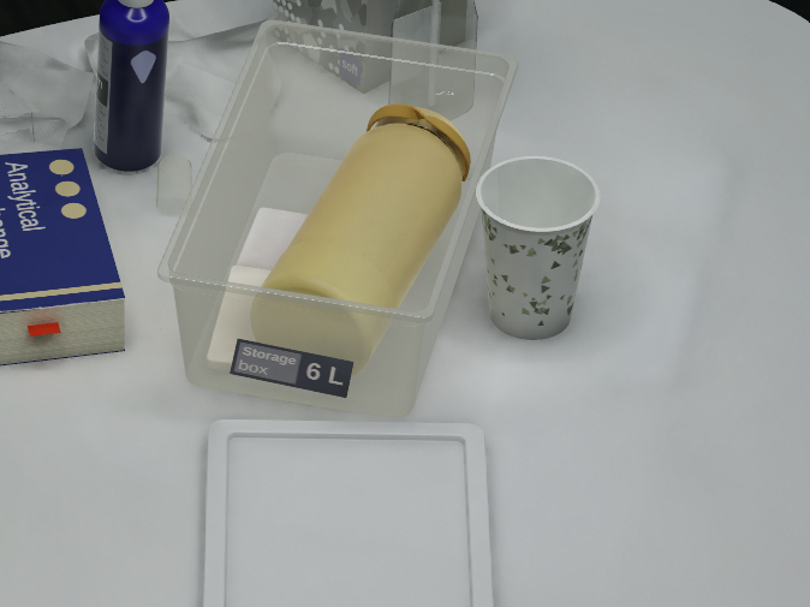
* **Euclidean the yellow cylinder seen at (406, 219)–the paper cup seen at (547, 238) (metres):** 0.11
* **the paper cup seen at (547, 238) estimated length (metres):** 0.13
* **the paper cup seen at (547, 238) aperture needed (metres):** 0.07
